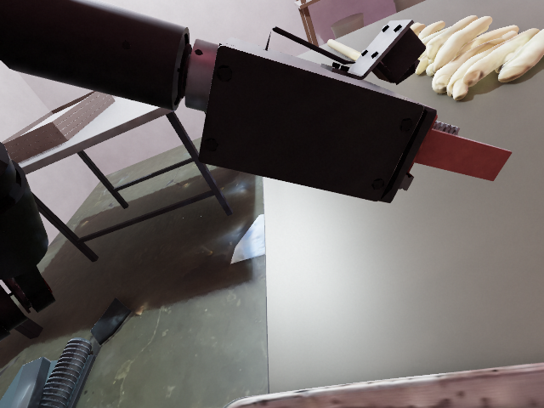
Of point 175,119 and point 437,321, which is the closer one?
point 437,321

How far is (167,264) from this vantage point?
6.331 ft

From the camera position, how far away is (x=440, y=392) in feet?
0.653

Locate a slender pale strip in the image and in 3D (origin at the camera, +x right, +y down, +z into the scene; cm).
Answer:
[488, 36], at (39.2, -30.3, 56.8)

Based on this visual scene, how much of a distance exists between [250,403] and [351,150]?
0.204m

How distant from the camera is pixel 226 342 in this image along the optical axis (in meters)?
1.330

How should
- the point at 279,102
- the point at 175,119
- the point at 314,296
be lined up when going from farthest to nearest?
1. the point at 175,119
2. the point at 314,296
3. the point at 279,102

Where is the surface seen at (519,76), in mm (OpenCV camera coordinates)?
(383, -196, 483)

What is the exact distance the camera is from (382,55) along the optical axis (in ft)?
0.536

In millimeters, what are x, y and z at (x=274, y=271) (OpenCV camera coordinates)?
(2, 79, 364)

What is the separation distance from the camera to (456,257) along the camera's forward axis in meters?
0.290

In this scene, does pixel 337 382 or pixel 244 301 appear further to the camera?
pixel 244 301

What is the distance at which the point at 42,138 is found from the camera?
162.5 cm

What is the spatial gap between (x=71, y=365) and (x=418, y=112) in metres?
1.823

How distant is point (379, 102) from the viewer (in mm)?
119

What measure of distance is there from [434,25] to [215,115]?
32.48 inches

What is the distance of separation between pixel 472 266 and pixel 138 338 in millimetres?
1636

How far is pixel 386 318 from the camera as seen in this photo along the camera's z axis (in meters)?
0.271
